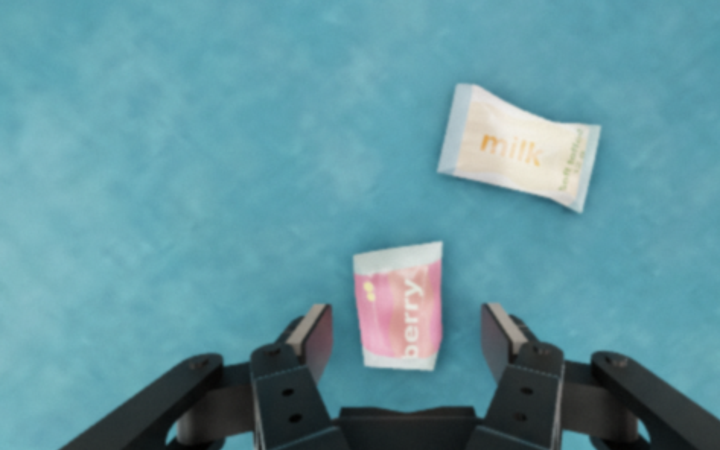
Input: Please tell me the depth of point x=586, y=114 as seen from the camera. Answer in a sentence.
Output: Point x=586, y=114 sits 14.4 cm from the camera.
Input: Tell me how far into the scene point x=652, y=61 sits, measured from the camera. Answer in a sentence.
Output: The z-distance from the camera to point x=652, y=61 is 13.6 cm.
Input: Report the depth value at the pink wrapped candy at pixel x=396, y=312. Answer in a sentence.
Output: The pink wrapped candy at pixel x=396, y=312 has a depth from the camera of 15.7 cm.
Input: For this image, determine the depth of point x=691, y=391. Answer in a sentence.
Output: The estimated depth of point x=691, y=391 from the camera is 15.5 cm.
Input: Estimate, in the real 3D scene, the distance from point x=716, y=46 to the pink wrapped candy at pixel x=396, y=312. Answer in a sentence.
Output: A straight line from point x=716, y=46 to the pink wrapped candy at pixel x=396, y=312 would be 19.9 cm long.
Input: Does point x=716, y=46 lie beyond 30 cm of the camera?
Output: no
